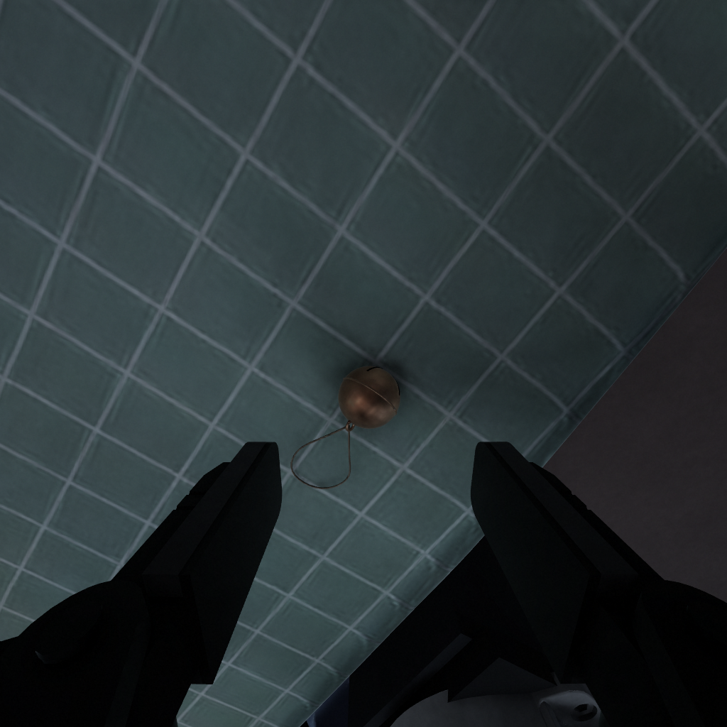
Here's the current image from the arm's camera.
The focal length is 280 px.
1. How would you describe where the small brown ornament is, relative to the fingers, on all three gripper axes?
Left 0.3 cm; up 0.9 cm; forward 4.0 cm.
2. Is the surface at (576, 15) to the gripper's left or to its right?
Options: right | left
right
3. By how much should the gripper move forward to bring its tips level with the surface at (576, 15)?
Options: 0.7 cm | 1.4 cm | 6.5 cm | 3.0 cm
6.5 cm
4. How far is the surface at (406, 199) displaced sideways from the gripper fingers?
Right 1.4 cm.
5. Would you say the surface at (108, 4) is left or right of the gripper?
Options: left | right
left
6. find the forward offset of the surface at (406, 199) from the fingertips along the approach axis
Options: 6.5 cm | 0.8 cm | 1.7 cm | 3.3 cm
6.5 cm
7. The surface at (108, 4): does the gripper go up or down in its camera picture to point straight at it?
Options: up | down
up
